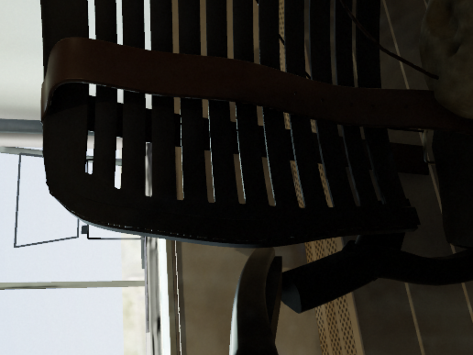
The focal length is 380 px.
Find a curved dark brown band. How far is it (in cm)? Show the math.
Pixel: (358, 111)
Endpoints: (44, 79), (437, 101)
Apparent size = sqrt((437 - 44)^2 + (101 - 79)^2) = 394 px
True size: about 34.7 cm
Distance = focal length * true size / apparent size = 380 * 34.7 / 394 = 33.5 cm
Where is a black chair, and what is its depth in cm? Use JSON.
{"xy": [464, 167], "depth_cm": 43.5}
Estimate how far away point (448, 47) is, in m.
0.329
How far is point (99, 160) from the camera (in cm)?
33.5
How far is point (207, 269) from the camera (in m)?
0.499
